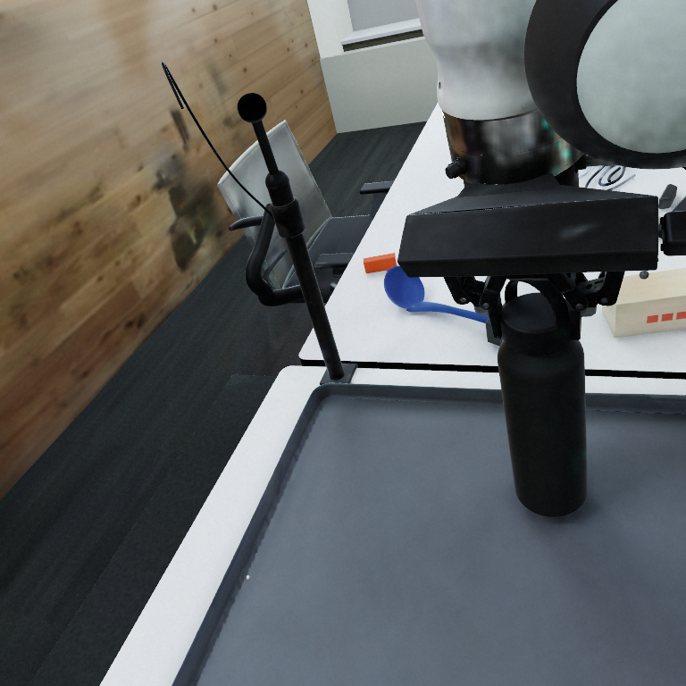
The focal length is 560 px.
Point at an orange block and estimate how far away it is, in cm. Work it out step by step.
Location: (384, 261)
Endpoints: (364, 266), (396, 260)
Span in the image = √((396 - 364)² + (266 - 260)²) = 33 px
Real span ≈ 6.4 cm
Distance = focal length · real span / span in the image = 560 · 6.4 / 33 = 108.6 cm
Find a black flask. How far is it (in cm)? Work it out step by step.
Location: (557, 474)
Endpoints: (506, 429), (585, 427)
Span in the image = √((585 - 506)² + (429 - 427)²) = 79 px
Real span ≈ 7.2 cm
Distance = focal length · real span / span in the image = 560 · 7.2 / 79 = 51.0 cm
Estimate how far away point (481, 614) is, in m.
0.544
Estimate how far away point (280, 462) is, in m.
0.734
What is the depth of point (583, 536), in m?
0.581
